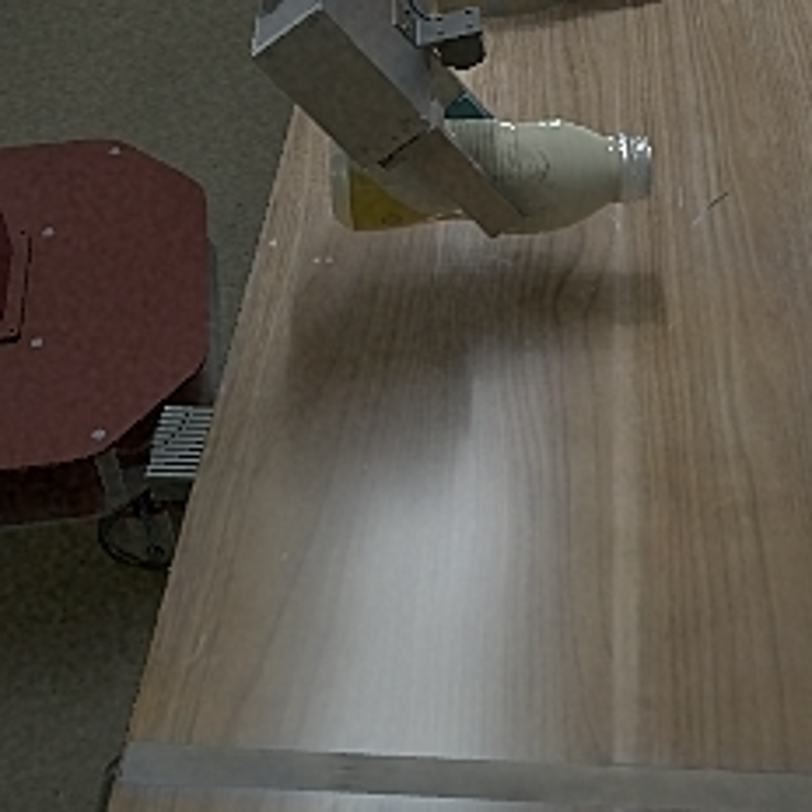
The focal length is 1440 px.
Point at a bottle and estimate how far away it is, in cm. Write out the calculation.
Pixel: (551, 162)
Edge pixels: (490, 176), (654, 176)
Span in pixels = 654 - 490 = 164 px
Physical span ~ 9.3 cm
Depth = focal length * physical span / span in pixels = 1440 * 9.3 / 164 = 81.7 cm
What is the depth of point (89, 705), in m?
1.589
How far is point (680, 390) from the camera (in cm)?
78.1
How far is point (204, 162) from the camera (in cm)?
226.7
